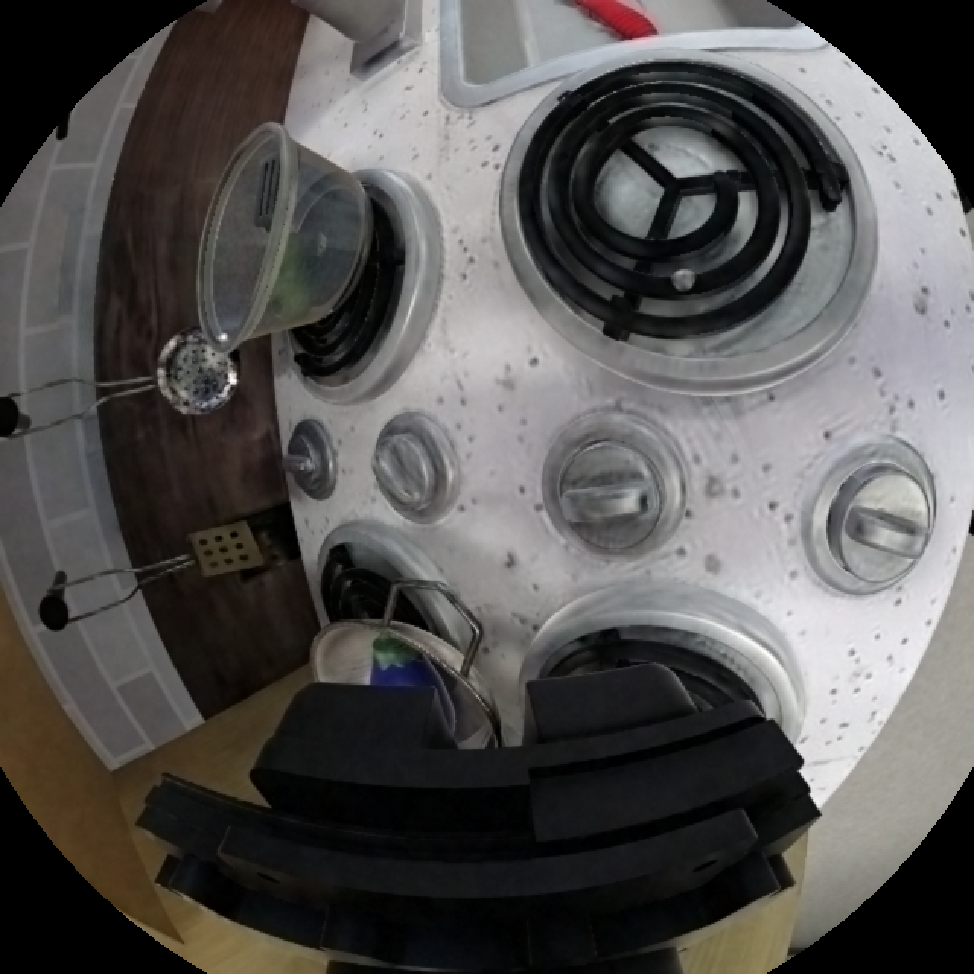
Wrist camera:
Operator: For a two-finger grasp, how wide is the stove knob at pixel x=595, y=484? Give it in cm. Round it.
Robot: approx. 4 centimetres
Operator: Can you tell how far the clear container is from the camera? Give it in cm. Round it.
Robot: approx. 11 centimetres
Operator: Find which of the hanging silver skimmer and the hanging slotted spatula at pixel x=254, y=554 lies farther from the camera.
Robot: the hanging slotted spatula
